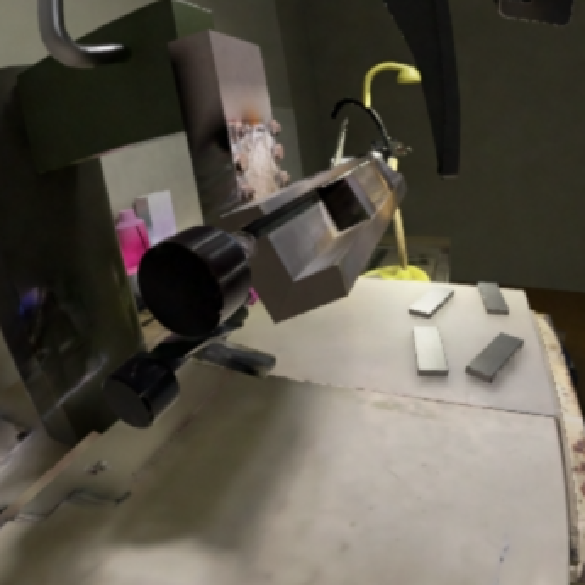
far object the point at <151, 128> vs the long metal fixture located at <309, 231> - The point at <151, 128>.
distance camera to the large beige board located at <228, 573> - 6.1 in.
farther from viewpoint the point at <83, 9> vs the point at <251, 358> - The point at <83, 9>.
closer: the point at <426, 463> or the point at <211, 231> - The point at <211, 231>.
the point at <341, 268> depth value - 6.0 in.
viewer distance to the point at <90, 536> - 6.7 in.
